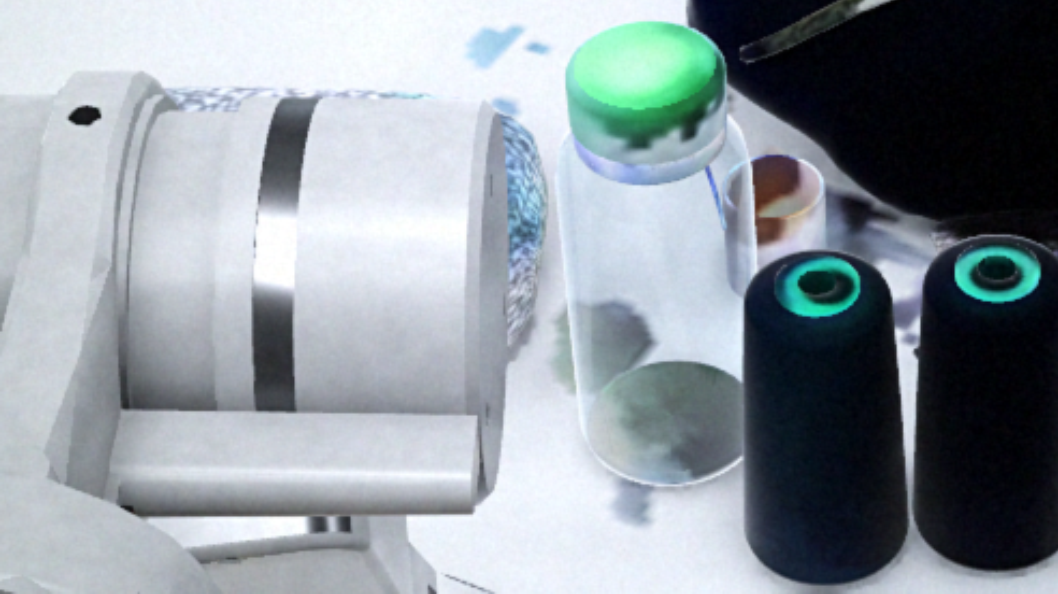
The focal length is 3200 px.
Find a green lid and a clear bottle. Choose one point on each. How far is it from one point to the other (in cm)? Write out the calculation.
Green lid: at (633, 65), depth ≈ 103.8 cm
Clear bottle: at (637, 328), depth ≈ 106.8 cm
Difference in the image plane ≈ 8.7 cm
Depth difference = 106.8 - 103.8 = 3.0 cm
Straight-line distance = sqrt(difference in the image plane^2 + depth difference^2) = sqrt(8.7^2 + 3.0^2) = 9.2 cm
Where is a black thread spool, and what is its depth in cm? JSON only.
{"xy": [970, 465], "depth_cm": 104.7}
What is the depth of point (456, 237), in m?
0.487
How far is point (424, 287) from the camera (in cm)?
48.6
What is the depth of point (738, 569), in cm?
108.7
